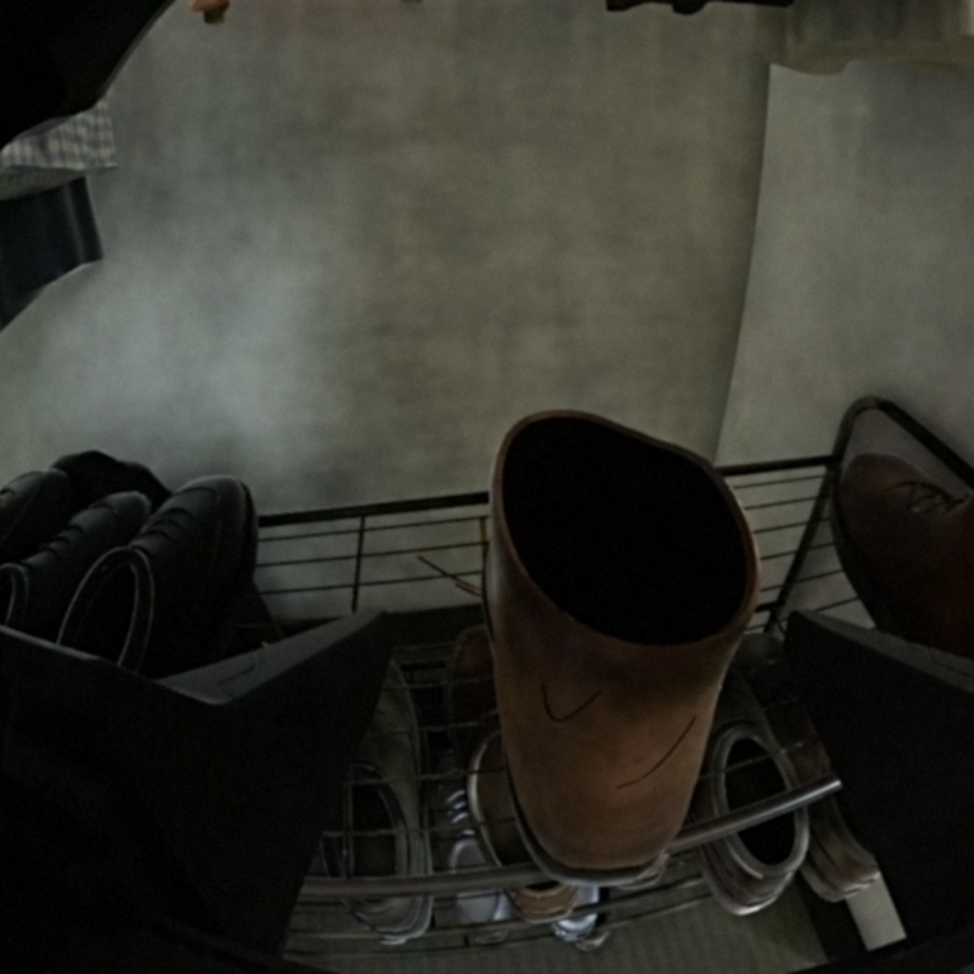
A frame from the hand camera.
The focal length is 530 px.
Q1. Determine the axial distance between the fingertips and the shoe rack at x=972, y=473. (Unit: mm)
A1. 212 mm

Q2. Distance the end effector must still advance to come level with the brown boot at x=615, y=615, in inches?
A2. 6.7 in

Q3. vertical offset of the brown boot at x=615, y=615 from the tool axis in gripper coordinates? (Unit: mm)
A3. down by 77 mm

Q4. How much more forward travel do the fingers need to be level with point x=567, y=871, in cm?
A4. 4.0 cm

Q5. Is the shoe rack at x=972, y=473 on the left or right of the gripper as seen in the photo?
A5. right

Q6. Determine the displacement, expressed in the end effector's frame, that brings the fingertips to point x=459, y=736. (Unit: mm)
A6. left by 85 mm / down by 229 mm / forward by 245 mm

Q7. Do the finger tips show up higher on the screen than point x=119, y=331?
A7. no

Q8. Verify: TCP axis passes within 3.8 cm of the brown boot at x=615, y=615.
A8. no

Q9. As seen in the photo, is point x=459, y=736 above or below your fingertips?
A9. below

